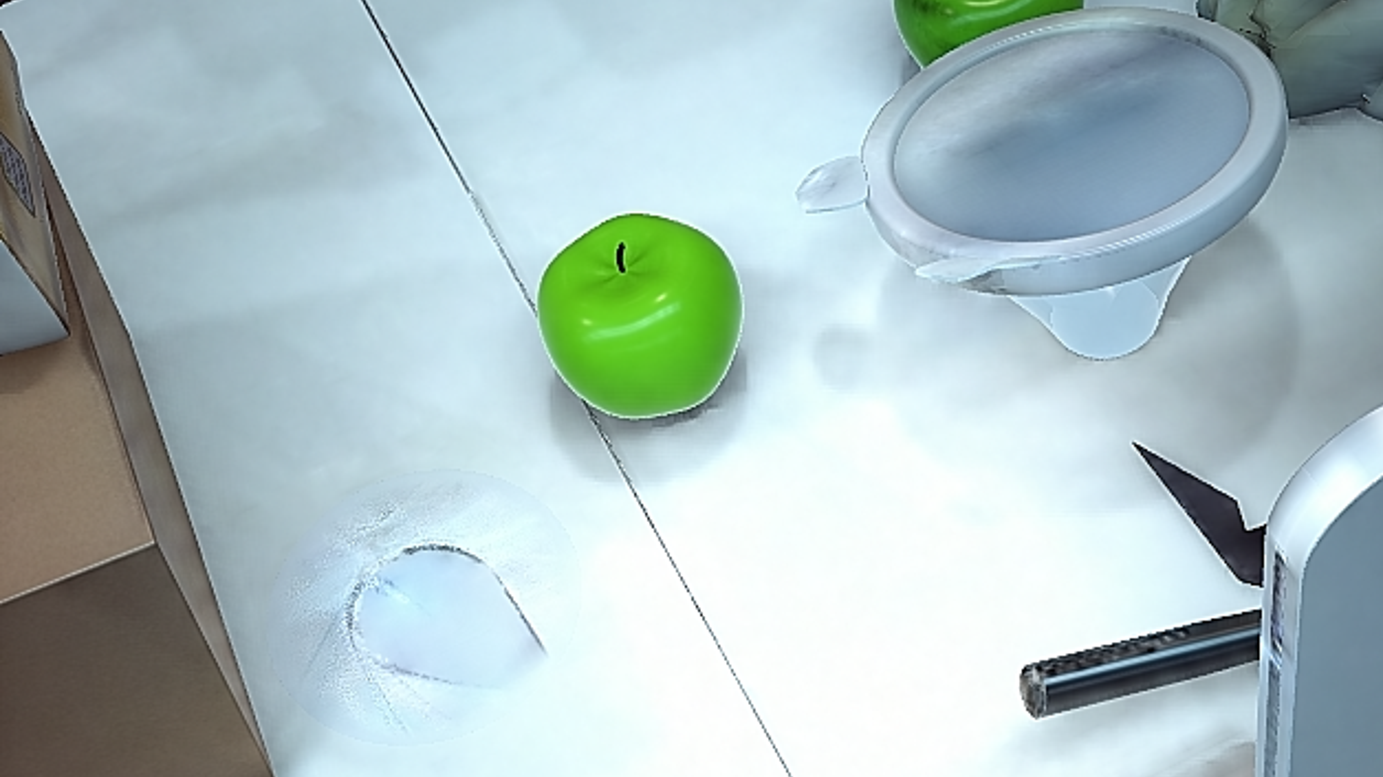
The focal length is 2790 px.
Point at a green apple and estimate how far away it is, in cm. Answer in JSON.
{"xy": [611, 324], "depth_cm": 105.8}
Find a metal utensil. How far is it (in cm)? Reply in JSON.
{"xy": [1181, 663], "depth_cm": 95.7}
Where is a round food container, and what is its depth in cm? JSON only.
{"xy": [1089, 307], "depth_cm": 106.1}
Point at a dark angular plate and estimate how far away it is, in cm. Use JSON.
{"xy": [1236, 551], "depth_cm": 105.3}
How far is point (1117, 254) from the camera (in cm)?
99.8
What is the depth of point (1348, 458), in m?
0.68
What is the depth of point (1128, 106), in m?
1.06
